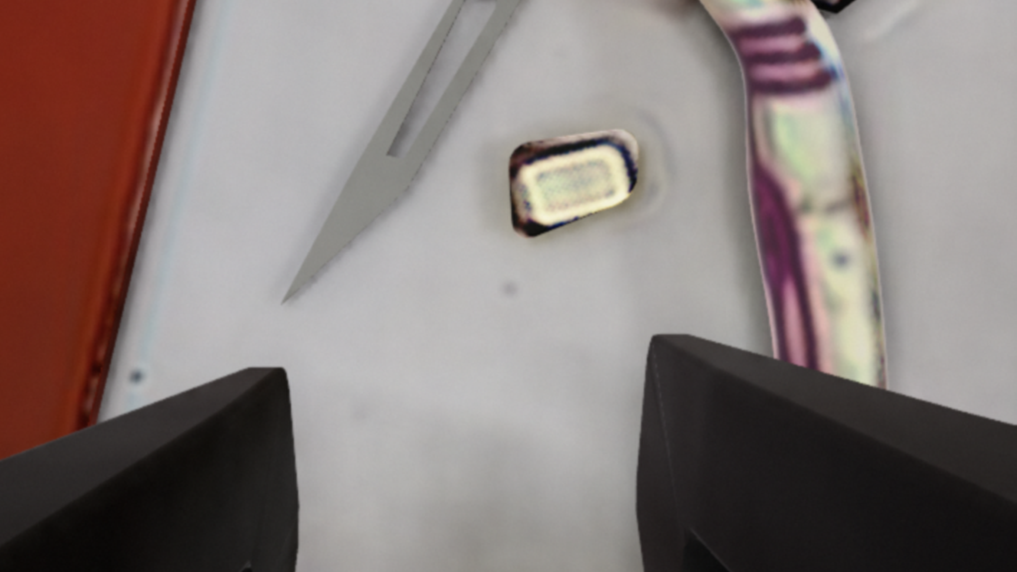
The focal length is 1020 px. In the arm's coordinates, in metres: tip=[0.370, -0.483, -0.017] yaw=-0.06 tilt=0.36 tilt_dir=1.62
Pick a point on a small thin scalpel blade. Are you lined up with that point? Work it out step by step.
Small thin scalpel blade: at (379, 185)
Spot straight below the gripper: (477, 364)
Error right in the picture: about -0.010 m
Error up in the picture: about 0.018 m
Picture right, in the arm's axes = (cos(yaw), sin(yaw)) = (cos(-0.06), sin(-0.06)) = (0.998, -0.060)
Picture up, in the arm's axes = (-sin(yaw), cos(yaw)) = (0.060, 0.998)
Move = error right * picture right + error up * picture up = -0.010 * (0.998, -0.060) + 0.018 * (0.060, 0.998) = (-0.009, 0.019) m
New position = tip + move = (0.370, -0.483) + (-0.009, 0.019) = (0.361, -0.464) m
Distance to move = sqrt((-0.009)^2 + 0.019^2) = 0.021 m
Lined up (within 0.02 m)? 0.021 >= 0.02, so no
